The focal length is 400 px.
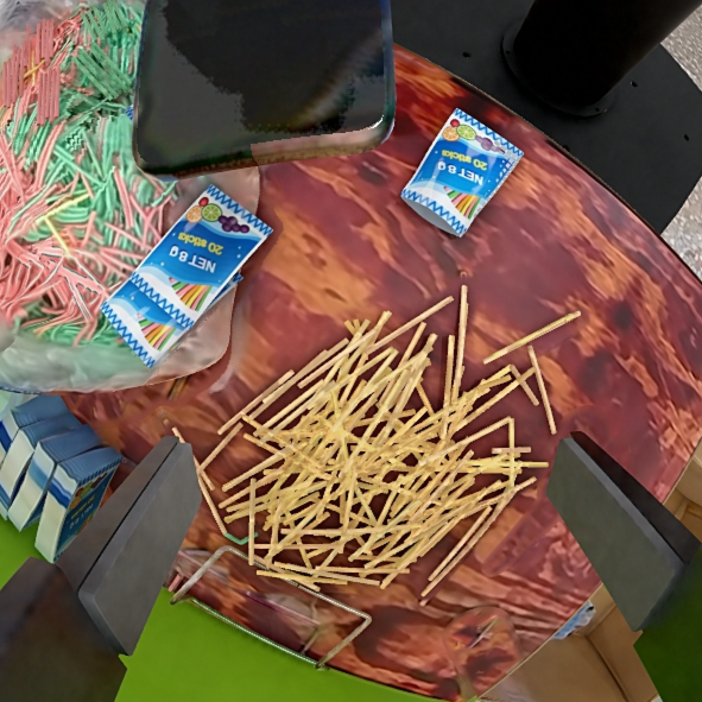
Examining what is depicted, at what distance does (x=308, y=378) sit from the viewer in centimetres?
27.1

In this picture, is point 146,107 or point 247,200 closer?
point 146,107

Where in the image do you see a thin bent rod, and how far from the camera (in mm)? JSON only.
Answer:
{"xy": [181, 593], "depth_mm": 244}

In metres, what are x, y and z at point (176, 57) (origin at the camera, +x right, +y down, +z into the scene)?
(-0.044, -0.075, 0.075)

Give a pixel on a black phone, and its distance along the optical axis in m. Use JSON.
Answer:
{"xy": [267, 21], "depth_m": 0.074}

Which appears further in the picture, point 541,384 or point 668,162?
point 668,162

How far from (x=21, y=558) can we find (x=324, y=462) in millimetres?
281

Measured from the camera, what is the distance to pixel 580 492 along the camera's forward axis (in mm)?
76

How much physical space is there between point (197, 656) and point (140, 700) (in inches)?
2.89

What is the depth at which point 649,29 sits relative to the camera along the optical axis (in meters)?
0.235

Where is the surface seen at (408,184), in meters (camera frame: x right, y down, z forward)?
(0.040, -0.116, 0.260)

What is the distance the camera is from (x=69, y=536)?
25.7 centimetres

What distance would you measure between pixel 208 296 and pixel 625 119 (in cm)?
64.0

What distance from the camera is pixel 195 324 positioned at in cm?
26.2

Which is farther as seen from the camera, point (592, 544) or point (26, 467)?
point (26, 467)

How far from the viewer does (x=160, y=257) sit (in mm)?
255

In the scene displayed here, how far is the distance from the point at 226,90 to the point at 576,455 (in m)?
0.117

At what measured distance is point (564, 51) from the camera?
340 mm

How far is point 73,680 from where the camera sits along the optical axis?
0.033 meters
